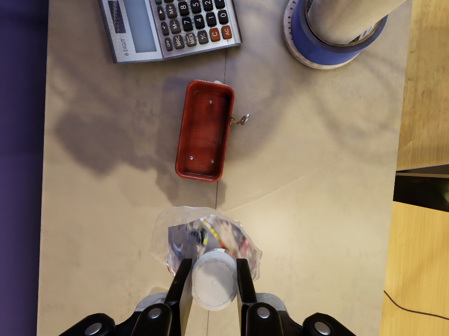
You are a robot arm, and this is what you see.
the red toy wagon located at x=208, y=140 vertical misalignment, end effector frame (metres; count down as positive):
-0.091
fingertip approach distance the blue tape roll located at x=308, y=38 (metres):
0.092
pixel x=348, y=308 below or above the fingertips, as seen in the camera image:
below
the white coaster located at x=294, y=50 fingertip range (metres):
0.246
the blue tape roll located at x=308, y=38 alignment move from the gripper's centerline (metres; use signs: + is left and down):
(-0.094, -0.196)
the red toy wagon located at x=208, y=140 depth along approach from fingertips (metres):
0.098
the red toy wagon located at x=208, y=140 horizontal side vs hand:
left
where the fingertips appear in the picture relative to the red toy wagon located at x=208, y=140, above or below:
below
